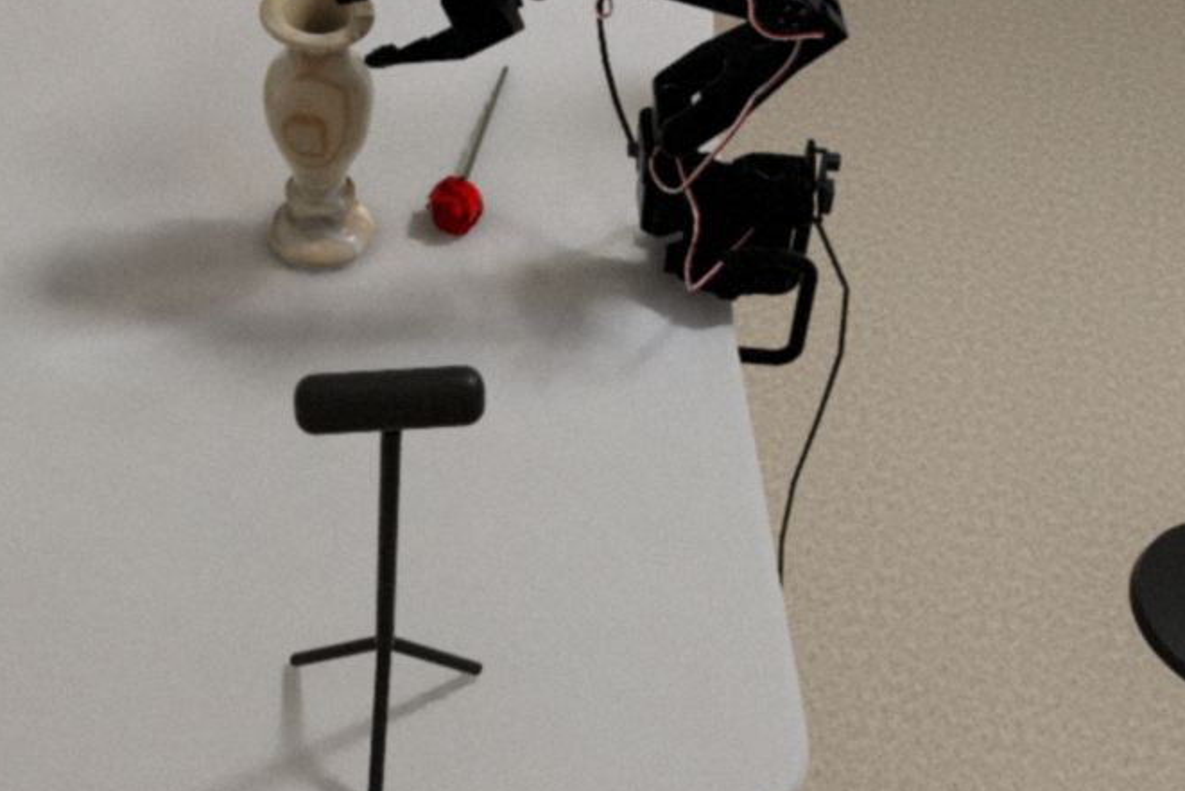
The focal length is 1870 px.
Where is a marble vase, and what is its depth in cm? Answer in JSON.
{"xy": [314, 106], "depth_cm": 121.0}
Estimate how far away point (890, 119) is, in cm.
275.9
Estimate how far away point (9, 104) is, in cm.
140.8
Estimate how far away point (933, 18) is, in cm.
295.4
